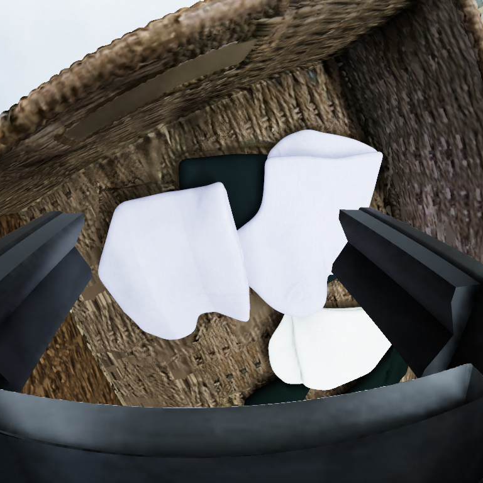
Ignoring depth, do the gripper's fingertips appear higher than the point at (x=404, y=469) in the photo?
Yes.
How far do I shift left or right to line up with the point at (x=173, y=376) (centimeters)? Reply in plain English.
Best guess: 2.4 centimetres left.
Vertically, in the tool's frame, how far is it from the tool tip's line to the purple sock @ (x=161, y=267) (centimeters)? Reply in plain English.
Roughly 4.0 centimetres down.
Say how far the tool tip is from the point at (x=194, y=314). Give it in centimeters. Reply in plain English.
It measures 9.8 centimetres.
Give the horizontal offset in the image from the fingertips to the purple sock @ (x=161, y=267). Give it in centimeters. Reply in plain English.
Around 2.5 centimetres left.
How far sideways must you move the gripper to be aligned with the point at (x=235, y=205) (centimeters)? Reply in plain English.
From here, 1.7 centimetres right.
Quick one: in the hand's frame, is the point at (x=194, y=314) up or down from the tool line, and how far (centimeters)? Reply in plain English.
Move the gripper 7.5 centimetres down.
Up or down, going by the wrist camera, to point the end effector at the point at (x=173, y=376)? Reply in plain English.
That's a move down.
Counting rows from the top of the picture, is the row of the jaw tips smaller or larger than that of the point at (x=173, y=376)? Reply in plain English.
The row number is smaller for the jaw tips.
